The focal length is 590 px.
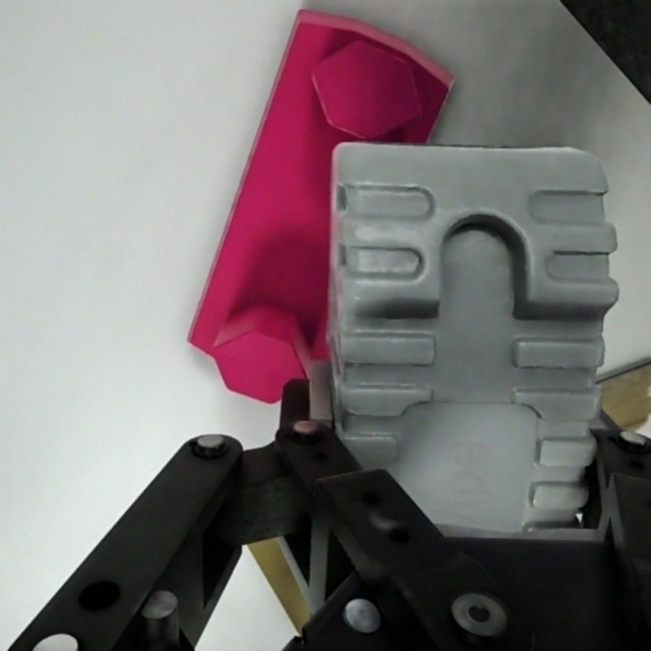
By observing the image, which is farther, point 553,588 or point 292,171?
point 292,171

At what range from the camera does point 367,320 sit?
119 millimetres

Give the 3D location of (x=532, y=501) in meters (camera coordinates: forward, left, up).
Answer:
(0.126, -0.044, -0.038)

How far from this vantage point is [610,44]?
89.2 cm

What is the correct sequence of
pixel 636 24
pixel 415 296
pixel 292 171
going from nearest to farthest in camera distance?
pixel 415 296 → pixel 292 171 → pixel 636 24

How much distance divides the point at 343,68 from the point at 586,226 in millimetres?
94

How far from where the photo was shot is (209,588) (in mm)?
106

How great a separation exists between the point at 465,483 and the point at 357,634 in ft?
0.190

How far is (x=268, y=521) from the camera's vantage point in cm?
11.6

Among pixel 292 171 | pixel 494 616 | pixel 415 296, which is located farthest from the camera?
pixel 292 171

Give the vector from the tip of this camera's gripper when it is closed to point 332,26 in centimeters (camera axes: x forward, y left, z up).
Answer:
(3.4, 2.7, 12.2)

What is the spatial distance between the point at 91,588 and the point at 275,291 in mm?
162

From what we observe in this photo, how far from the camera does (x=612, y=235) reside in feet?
0.385

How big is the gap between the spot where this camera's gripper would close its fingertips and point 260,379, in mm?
64

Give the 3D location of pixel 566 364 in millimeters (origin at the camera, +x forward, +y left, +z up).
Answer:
(120, -49, -8)

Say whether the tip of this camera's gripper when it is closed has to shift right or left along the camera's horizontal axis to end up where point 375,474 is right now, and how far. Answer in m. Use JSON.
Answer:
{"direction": "left", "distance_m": 0.020}

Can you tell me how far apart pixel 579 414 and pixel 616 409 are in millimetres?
168

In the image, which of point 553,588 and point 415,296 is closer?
point 553,588

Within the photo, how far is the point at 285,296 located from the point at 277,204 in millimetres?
36

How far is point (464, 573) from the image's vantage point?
0.076 metres

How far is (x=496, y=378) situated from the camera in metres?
0.121

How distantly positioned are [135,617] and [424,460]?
0.220 ft

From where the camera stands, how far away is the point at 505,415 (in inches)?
4.82

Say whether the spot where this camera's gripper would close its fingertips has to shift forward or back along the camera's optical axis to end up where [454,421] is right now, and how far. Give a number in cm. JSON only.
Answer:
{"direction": "back", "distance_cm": 4.8}

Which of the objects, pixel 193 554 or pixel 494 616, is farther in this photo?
pixel 193 554

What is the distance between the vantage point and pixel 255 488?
0.113 metres

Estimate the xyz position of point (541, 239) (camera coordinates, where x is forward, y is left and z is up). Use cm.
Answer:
(11.6, -4.3, 1.7)
